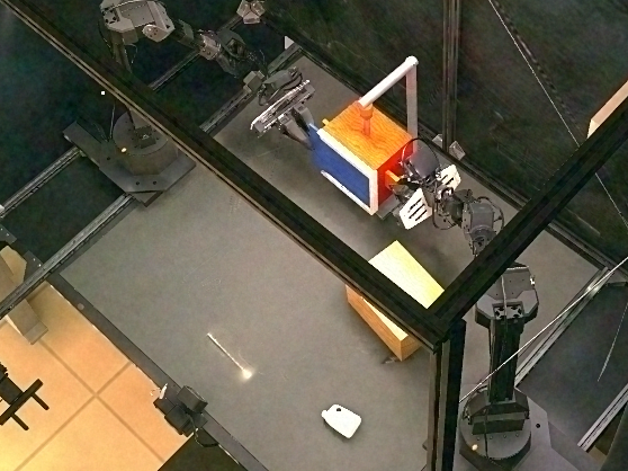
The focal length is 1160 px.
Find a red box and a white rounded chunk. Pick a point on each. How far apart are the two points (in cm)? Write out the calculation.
Red box: at (350, 133), depth ~ 225.5 cm
White rounded chunk: at (348, 427), depth ~ 212.3 cm
Gap in the image plane ~ 53.9 cm
Depth gap = 225.5 - 212.3 = 13.2 cm
Total distance = sqrt(gap in the image plane**2 + depth gap**2) = sqrt(53.9**2 + 13.2**2) = 55.5 cm
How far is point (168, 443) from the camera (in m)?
2.938
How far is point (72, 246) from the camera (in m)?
2.369
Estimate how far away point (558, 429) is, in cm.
209.4
